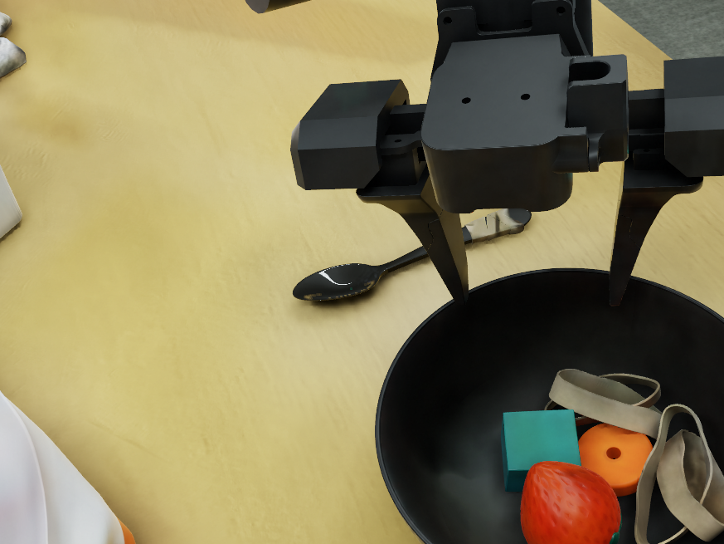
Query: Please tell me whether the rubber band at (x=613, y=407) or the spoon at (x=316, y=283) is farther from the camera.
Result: The spoon
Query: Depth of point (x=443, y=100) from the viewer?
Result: Approx. 33 cm
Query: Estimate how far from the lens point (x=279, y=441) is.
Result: Approx. 50 cm
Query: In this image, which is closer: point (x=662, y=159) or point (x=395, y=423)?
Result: Point (x=662, y=159)
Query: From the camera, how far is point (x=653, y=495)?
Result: Approx. 44 cm
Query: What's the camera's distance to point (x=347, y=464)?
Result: Approx. 48 cm
